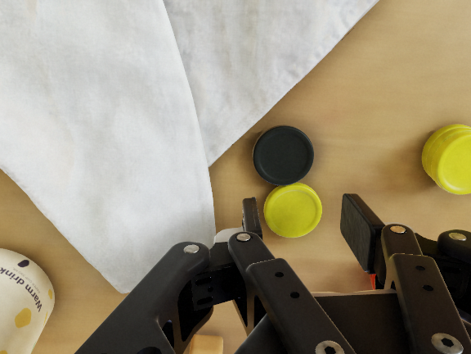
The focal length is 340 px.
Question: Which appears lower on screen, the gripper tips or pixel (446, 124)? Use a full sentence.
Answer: The gripper tips are lower in the 2D image.

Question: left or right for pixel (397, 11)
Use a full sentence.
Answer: Relative to the end effector, pixel (397, 11) falls on the right.

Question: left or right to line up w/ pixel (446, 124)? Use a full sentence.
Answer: To line up with pixel (446, 124), the gripper must shift right.

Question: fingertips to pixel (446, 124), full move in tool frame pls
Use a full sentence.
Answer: Move 0.081 m to the right, 0.039 m up and 0.020 m forward.

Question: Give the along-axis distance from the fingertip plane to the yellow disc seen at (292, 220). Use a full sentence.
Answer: Ignoring sideways offset, the yellow disc seen at (292, 220) is ahead of the fingertips along the gripper's pointing direction by 0.014 m.

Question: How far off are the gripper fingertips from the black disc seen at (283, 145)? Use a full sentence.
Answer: The black disc seen at (283, 145) sits 0.034 m from the gripper's fingertips.

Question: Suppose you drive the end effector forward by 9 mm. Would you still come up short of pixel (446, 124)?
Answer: Yes.

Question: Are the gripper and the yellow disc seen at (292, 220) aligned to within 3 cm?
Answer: Yes.

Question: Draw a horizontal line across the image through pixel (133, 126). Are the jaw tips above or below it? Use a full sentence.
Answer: In the image, the jaw tips are below pixel (133, 126).

